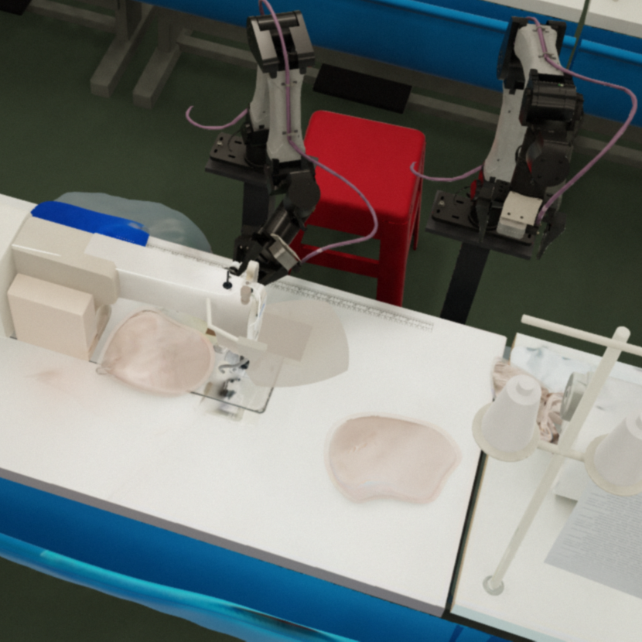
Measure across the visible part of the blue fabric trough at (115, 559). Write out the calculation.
Actual span ≈ 12.8 cm
Endpoints: (105, 593), (129, 518)
Span in pixels = √((129 - 105)² + (593 - 518)²) = 79 px
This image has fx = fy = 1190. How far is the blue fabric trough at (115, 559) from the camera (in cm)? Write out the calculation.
Distance from the camera = focal length × actual span / span in pixels = 1190 × 12.8 / 79 = 192.8 cm
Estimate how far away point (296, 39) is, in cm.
201.3
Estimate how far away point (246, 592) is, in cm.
206.4
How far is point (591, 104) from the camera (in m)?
2.845
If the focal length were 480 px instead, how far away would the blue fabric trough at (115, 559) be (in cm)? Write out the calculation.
Distance from the camera = focal length × actual span / span in pixels = 480 × 12.8 / 79 = 77.8 cm
